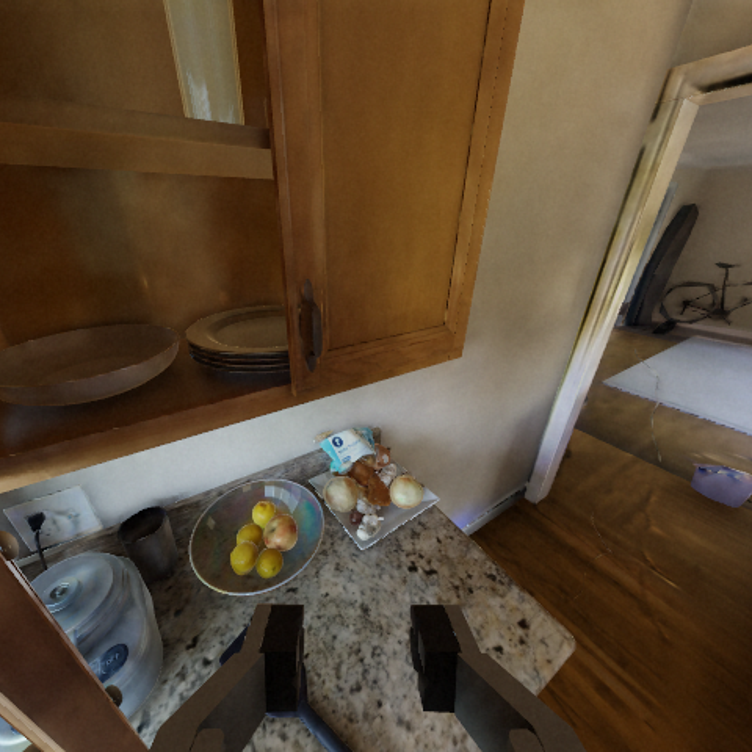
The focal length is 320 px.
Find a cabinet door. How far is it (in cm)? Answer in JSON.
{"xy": [381, 260], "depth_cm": 44.9}
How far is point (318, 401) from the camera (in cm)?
90.1
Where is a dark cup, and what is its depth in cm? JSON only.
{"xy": [151, 545], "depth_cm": 66.9}
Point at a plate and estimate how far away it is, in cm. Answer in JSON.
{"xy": [262, 329], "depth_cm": 57.8}
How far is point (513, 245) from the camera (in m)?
1.077
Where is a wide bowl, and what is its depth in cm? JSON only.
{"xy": [52, 361], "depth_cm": 50.2}
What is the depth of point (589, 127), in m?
1.051
